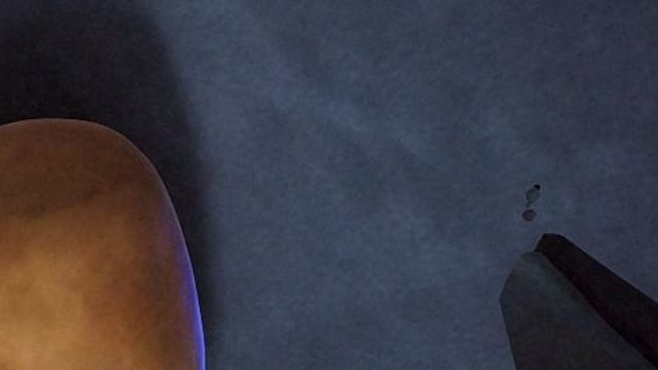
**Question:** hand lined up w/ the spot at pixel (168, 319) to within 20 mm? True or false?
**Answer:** False.

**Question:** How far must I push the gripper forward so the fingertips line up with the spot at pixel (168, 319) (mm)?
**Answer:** 30 mm.

